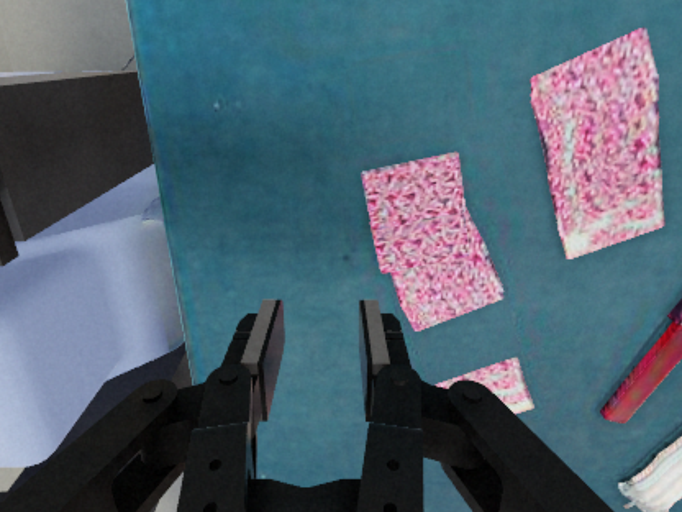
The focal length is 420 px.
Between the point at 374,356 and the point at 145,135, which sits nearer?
the point at 374,356

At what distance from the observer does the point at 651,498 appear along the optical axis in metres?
0.524

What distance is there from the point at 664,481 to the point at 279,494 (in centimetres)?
60.6

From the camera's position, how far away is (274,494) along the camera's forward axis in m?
0.091

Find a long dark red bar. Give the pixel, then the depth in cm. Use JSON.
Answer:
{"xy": [658, 366], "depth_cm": 44.9}

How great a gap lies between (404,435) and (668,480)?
23.24 inches

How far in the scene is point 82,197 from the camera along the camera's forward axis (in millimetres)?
486

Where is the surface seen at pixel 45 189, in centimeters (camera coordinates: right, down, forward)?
(-30.3, -6.9, 42.5)

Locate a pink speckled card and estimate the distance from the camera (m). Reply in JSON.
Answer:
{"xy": [384, 199], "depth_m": 0.375}

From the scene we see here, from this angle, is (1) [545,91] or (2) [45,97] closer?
(1) [545,91]

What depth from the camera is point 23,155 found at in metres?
0.394

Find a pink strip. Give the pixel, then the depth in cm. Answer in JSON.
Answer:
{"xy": [474, 288], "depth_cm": 41.8}

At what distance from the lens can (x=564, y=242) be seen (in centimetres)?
39.4

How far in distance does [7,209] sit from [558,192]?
50.3 cm

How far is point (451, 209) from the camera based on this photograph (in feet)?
1.241

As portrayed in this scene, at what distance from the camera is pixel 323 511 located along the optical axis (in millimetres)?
87

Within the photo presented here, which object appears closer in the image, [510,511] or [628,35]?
[510,511]

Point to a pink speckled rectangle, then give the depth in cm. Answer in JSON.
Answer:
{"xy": [574, 117], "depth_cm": 34.2}

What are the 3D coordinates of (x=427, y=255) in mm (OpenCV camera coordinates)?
(81, -2, 400)

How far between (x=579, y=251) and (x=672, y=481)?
0.324 meters

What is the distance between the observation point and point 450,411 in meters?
0.112
